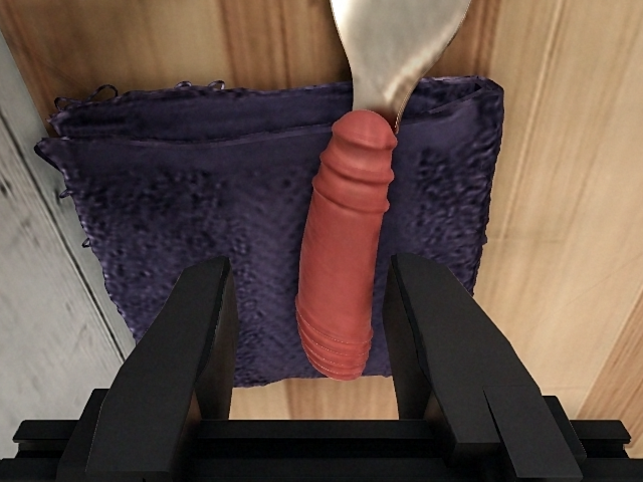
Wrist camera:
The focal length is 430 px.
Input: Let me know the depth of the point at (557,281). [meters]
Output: 0.141 m.
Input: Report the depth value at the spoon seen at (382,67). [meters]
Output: 0.089 m.
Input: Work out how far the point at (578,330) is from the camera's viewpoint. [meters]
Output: 0.154 m.
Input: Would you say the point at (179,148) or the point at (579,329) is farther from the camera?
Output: The point at (579,329).
